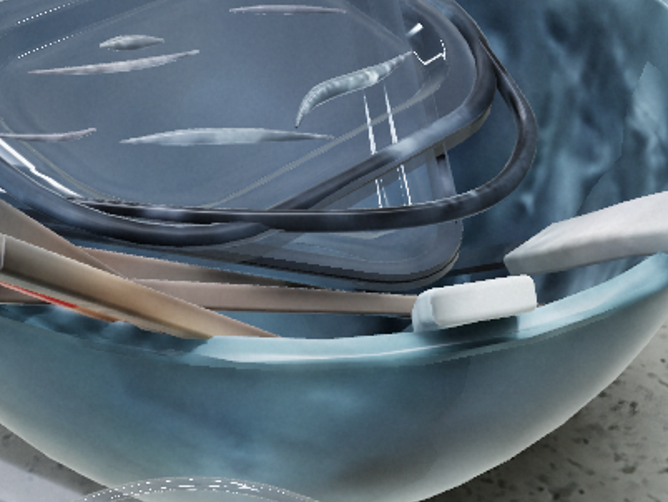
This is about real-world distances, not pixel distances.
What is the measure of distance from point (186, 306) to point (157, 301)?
0.012 metres

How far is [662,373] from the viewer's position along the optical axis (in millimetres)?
490

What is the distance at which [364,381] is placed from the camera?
1.051 ft

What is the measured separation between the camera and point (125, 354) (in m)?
0.311

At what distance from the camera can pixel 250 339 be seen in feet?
1.023

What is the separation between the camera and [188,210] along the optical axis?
366mm

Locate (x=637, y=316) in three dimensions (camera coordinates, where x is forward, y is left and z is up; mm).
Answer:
(353, -69, -15)

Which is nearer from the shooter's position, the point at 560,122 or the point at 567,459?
the point at 567,459

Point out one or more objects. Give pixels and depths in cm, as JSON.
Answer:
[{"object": "container lid", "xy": [135, 92], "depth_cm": 41.1}]

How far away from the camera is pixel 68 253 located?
279 mm

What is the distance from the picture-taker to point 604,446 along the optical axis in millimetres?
459

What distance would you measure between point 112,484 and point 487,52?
17.5 cm

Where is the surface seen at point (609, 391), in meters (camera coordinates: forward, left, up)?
(0.481, -0.086, -0.044)

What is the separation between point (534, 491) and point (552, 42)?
0.483ft

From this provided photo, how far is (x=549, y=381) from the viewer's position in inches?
13.62

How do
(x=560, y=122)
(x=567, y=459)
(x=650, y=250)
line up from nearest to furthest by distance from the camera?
(x=650, y=250), (x=567, y=459), (x=560, y=122)

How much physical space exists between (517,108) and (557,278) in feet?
0.201
